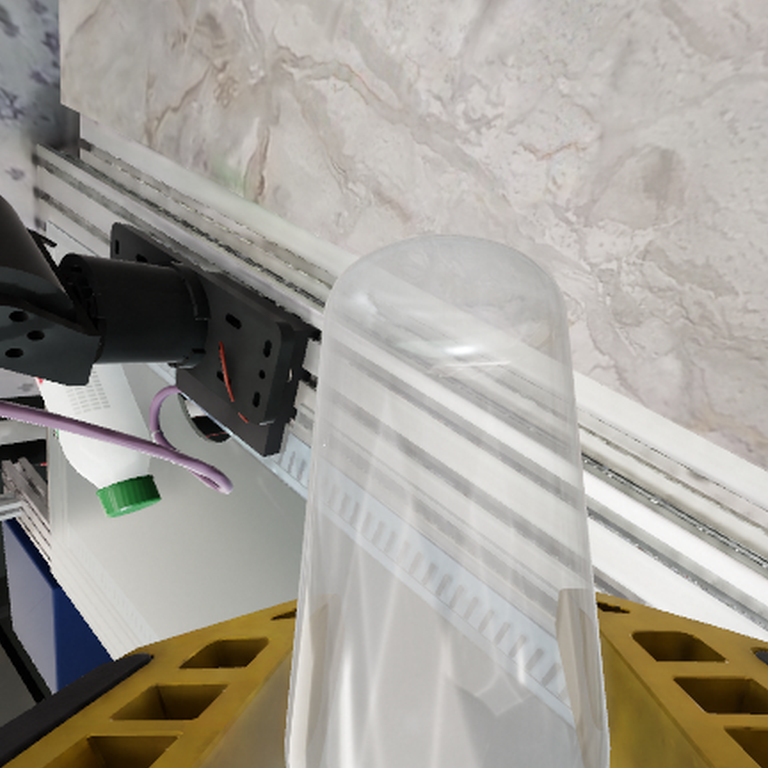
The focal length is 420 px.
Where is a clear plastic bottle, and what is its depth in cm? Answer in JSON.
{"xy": [436, 575], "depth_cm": 5.3}
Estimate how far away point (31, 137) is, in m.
0.41
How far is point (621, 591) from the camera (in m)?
0.21
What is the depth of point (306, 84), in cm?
23.4
